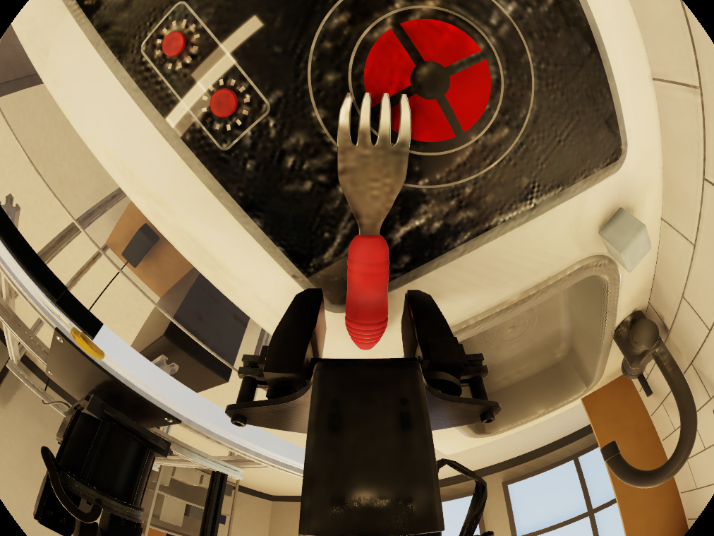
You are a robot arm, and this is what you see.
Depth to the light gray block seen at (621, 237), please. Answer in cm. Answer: 11.3 cm
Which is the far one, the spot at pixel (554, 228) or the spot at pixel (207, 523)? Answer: the spot at pixel (207, 523)
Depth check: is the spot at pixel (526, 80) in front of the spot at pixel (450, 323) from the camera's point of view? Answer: yes
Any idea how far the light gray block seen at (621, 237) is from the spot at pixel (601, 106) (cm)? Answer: 7.1 cm
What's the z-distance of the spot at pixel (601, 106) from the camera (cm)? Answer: 8.7 cm
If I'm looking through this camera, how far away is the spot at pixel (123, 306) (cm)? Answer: 92.7 cm
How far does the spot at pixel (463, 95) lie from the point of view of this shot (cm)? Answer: 9.4 cm
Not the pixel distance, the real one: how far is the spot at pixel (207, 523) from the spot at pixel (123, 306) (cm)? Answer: 102.2 cm
